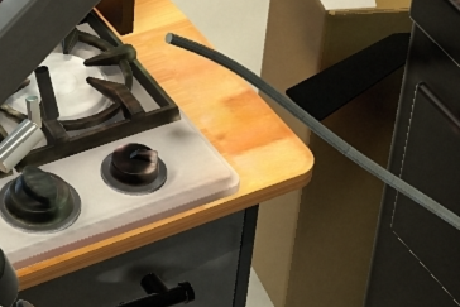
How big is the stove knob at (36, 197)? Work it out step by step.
True span ≈ 4.8 cm
Opposite edges: (10, 184), (70, 214)
Apparent span = √((70 - 10)² + (214 - 184)²) = 67 px
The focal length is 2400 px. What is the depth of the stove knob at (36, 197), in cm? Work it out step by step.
Distance from the camera = focal length × true span / apparent span = 2400 × 4.8 / 67 = 171.9 cm
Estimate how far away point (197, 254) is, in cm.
180.1
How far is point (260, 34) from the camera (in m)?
2.788
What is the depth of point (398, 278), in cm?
228.6
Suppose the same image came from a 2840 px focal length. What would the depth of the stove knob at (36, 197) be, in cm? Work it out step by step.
Distance from the camera = focal length × true span / apparent span = 2840 × 4.8 / 67 = 203.5 cm
